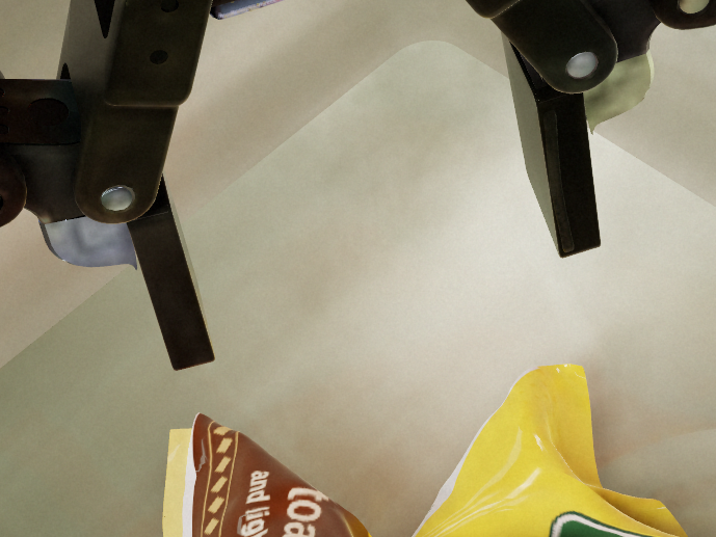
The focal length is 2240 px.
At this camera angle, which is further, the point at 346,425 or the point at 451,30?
the point at 451,30

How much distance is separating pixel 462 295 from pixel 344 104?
0.066 m

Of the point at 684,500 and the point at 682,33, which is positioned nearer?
the point at 684,500

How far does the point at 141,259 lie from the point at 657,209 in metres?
0.168

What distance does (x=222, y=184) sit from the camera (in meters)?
0.506

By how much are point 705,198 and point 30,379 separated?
0.490 feet

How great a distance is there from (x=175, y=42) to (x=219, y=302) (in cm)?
18.7

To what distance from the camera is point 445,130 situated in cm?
50.4

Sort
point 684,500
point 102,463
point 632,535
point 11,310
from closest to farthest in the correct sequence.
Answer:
point 632,535
point 684,500
point 102,463
point 11,310

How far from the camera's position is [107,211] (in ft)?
1.070

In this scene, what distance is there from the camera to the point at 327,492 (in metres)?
0.447

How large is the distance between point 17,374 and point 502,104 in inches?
4.88

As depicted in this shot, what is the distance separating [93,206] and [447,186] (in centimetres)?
17.8

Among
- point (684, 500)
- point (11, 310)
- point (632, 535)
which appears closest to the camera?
point (632, 535)

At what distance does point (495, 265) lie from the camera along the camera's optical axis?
47.6cm

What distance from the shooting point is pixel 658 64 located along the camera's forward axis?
19.51 inches

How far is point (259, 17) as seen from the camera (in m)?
0.524

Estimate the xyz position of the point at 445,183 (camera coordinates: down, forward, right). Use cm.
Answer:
(-1.9, 49.3, 1.9)

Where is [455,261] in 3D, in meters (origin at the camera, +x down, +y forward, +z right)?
(-0.002, 0.479, 0.021)

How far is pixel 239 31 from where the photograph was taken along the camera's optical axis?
1.712 ft

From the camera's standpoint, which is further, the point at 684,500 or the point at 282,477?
the point at 684,500

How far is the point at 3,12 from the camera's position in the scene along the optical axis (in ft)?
1.609

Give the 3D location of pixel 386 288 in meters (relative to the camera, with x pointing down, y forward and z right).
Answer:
(0.004, 0.478, 0.006)
